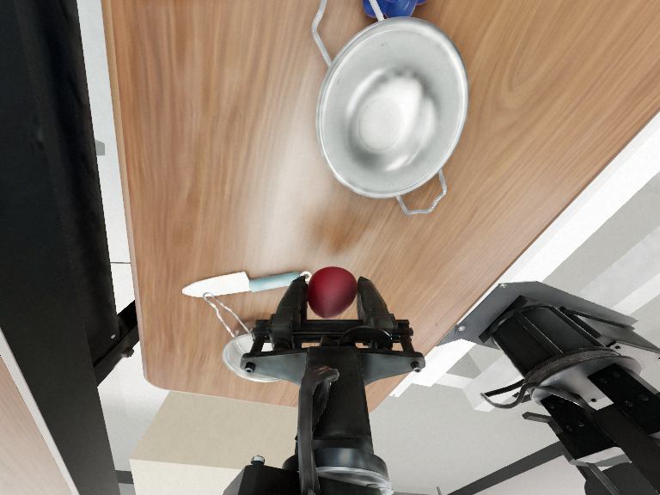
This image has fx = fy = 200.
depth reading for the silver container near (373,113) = 6.2 inches
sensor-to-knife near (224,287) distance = 9.0 inches
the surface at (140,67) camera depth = 5.6 inches
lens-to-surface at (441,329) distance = 10.9 inches
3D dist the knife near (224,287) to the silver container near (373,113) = 8.8 inches
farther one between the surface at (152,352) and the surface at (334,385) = the surface at (152,352)
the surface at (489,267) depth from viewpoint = 9.0 inches
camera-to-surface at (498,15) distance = 5.2 inches
